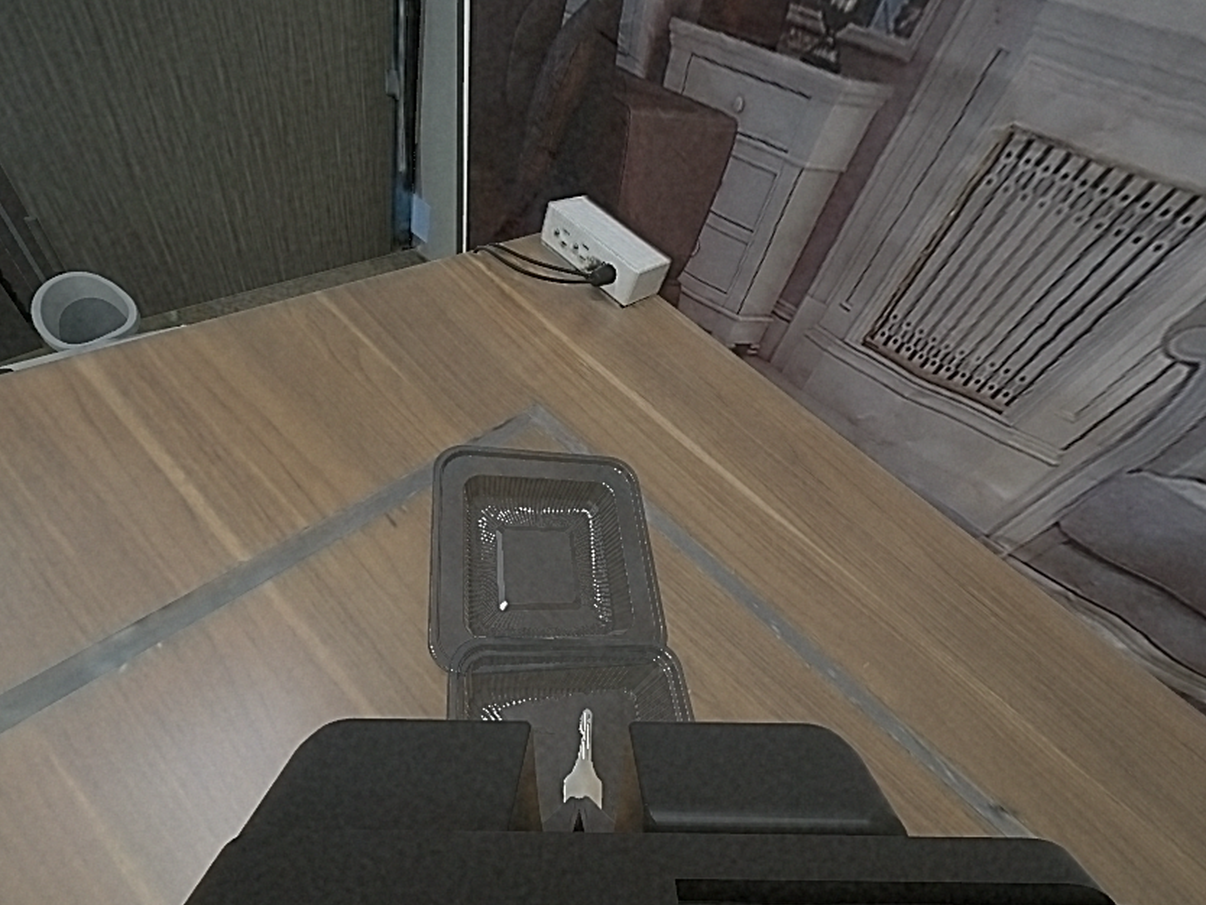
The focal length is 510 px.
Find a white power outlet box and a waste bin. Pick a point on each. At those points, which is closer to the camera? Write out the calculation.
White power outlet box: pixel (641, 273), depth ≈ 55.4 cm
Waste bin: pixel (58, 317), depth ≈ 110.9 cm
Compare the depths: 55.4 < 110.9
Closer to the camera: white power outlet box
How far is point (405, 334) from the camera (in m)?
0.46
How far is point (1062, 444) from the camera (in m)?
0.46
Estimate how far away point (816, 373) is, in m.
0.56
